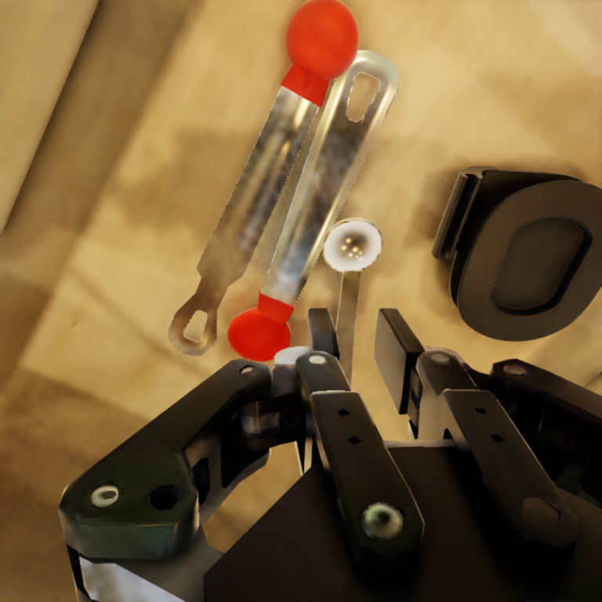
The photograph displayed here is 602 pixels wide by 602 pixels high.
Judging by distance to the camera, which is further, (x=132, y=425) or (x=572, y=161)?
(x=132, y=425)

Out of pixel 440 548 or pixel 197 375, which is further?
pixel 197 375

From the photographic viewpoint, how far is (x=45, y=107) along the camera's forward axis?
5.36 inches

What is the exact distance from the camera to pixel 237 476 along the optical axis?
0.376 feet

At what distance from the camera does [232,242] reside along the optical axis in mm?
168

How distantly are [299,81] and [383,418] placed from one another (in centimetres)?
15.2

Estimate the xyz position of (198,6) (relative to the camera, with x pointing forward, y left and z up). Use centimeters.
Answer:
(13.3, 2.9, 8.4)

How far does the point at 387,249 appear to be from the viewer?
6.90 inches

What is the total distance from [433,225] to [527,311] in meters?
0.05

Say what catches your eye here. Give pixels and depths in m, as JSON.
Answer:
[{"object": "black lid", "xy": [532, 219], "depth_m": 0.155}, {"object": "small steel measuring spoon", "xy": [360, 236], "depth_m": 0.170}]

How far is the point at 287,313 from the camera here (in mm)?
171

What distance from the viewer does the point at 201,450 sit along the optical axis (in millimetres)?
97

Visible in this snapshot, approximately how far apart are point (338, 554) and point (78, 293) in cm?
14.5

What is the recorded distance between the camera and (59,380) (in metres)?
0.20

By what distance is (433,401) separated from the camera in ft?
0.37

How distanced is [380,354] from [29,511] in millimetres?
205

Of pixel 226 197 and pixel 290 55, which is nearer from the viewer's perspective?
pixel 290 55

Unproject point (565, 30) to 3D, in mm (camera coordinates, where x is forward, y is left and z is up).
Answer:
(141, -81, 83)
